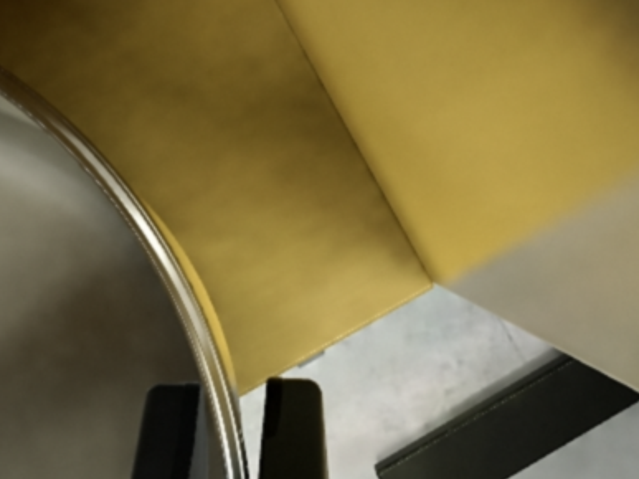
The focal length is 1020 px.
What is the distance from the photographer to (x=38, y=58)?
218 millimetres

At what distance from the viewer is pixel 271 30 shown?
0.220 metres

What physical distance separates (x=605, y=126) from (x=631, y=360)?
3.4 cm

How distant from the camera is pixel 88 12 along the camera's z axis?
218 mm

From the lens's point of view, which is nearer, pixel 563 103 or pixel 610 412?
pixel 563 103

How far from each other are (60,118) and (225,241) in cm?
11.0

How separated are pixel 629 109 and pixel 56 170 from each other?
128mm

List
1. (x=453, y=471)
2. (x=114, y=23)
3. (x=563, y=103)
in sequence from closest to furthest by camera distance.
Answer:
(x=563, y=103), (x=114, y=23), (x=453, y=471)

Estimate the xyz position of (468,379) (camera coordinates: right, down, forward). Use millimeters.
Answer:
(142, 133, 986)

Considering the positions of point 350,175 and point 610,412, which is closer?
point 350,175

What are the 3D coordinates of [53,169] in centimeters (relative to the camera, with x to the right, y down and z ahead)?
(-4.5, -1.2, 17.2)

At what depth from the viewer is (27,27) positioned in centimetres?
21.8

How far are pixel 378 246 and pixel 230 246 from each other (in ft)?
0.106

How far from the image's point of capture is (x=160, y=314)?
0.173m

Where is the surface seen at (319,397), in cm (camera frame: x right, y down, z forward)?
(0.0, 1.9, 12.1)

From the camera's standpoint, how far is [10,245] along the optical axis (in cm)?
17.4

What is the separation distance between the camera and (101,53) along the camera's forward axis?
219 mm

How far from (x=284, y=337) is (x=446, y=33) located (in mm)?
137

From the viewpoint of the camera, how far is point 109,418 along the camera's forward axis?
0.173 m

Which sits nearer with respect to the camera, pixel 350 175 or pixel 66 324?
pixel 66 324

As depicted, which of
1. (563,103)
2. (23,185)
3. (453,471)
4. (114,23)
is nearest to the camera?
(563,103)

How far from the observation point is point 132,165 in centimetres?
22.0

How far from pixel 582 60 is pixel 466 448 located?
0.919 meters
